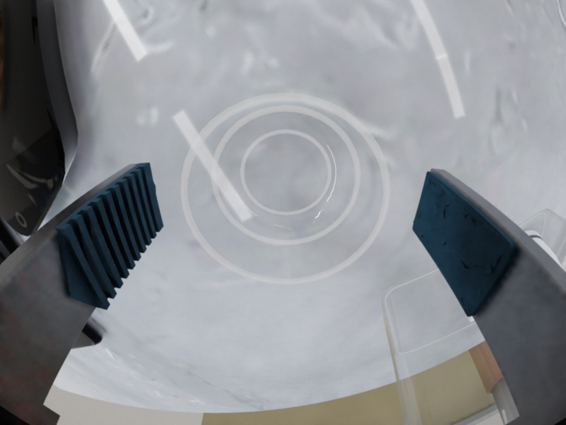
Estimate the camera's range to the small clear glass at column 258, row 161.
12.2 centimetres.
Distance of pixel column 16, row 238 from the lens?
15.3 centimetres.
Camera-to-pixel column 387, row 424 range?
116.0 centimetres.
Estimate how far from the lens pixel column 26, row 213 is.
10.9 centimetres.
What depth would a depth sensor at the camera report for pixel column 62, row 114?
9.1 centimetres.
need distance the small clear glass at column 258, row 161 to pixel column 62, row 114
11.6 centimetres.
